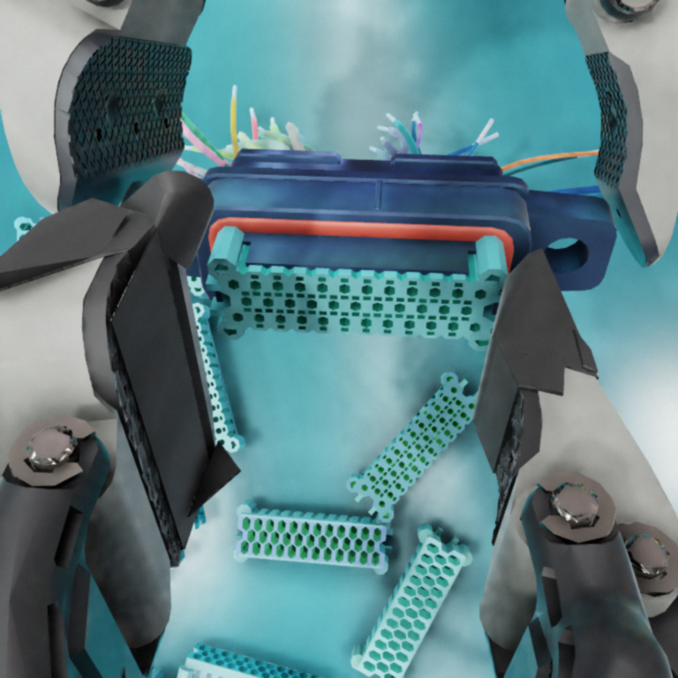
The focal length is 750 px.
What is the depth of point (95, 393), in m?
0.085
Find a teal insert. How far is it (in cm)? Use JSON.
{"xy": [397, 306], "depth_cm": 13.2}
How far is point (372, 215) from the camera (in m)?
0.130
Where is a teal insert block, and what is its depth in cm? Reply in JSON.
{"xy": [395, 463], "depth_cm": 23.9}
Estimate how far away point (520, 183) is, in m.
0.136
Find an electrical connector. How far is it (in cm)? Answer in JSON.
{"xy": [385, 227], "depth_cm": 13.0}
